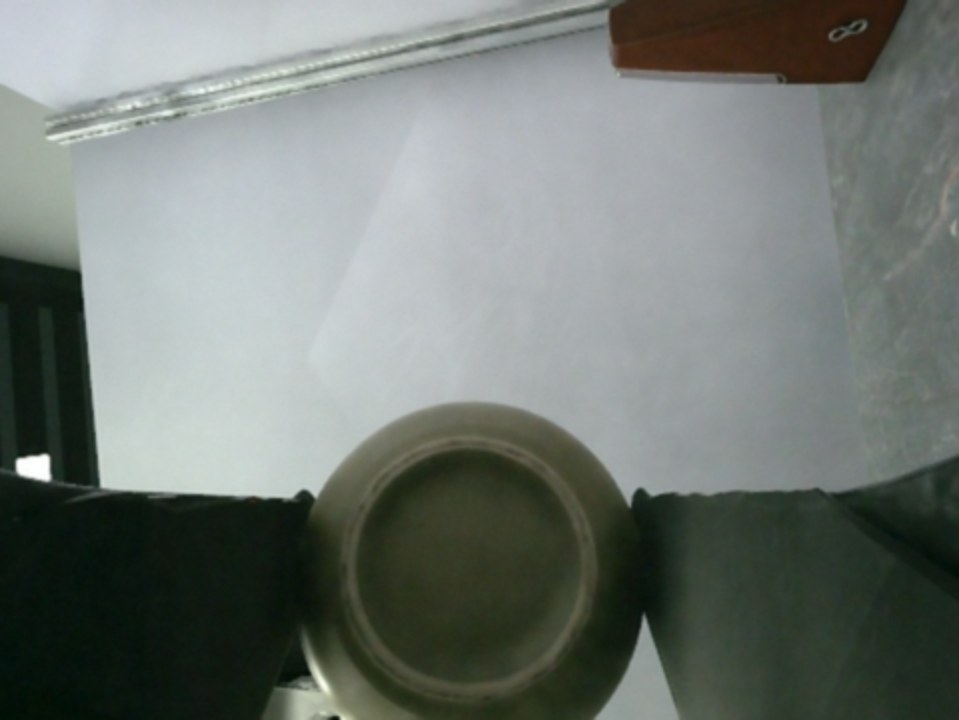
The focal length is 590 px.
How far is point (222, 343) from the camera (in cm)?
77.3
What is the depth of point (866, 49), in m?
0.439
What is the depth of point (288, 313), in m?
0.755
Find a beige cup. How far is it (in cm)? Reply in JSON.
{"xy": [486, 569], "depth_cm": 9.3}
